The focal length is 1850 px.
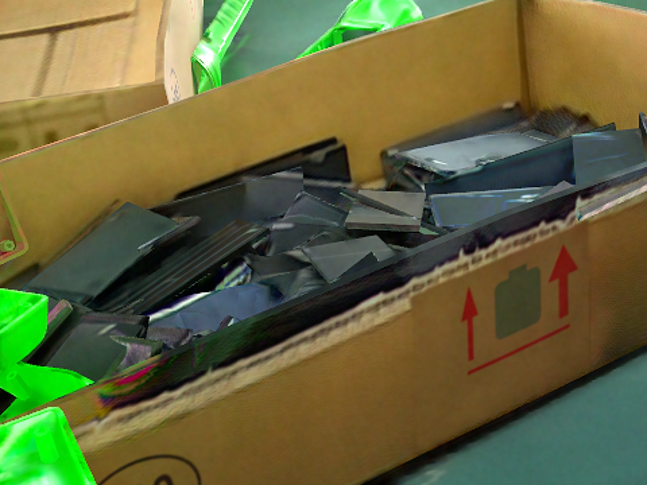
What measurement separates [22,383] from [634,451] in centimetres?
21.8

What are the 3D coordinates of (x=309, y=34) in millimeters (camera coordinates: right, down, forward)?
(-9, -132, 1172)

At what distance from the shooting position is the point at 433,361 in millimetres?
656

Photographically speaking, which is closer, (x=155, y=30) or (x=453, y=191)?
(x=453, y=191)

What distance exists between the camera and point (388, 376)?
64.4cm

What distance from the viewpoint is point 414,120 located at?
0.897m

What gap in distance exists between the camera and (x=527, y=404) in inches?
27.69

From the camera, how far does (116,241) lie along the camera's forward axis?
77.6 centimetres

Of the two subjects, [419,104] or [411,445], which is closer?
[411,445]

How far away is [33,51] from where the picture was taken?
3.645ft

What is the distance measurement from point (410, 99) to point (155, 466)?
34.5 centimetres

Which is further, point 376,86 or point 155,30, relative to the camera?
point 155,30

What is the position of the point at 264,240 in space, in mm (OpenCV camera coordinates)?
(-25, -1, 804)

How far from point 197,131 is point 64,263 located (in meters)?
0.090

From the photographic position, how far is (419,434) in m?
0.663

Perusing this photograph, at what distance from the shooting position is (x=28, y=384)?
2.112ft

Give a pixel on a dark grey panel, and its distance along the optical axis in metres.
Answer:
(109,252), 0.772 metres

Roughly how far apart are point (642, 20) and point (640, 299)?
0.189 meters
